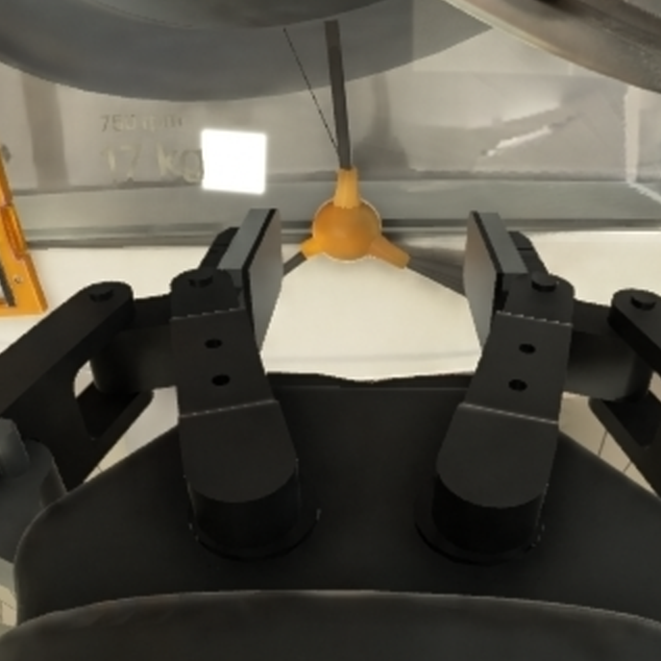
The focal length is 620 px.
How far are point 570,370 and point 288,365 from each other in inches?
7.02

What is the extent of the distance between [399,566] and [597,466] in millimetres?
29

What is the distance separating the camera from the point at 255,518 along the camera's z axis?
60mm

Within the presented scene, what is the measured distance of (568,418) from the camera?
1.364 m

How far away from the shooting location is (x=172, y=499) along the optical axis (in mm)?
70

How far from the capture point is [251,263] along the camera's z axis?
123mm

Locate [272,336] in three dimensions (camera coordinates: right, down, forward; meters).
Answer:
(-0.025, 0.003, 0.268)

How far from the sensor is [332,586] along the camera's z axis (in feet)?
0.195

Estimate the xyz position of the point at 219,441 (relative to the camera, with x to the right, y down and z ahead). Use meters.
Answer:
(-0.012, 0.012, 0.066)

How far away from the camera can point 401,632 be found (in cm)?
2.8

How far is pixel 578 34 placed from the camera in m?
0.114

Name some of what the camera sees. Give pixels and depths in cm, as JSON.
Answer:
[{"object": "side brush", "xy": [357, 228], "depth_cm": 22.7}]

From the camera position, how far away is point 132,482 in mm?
72

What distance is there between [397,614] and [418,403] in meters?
0.056
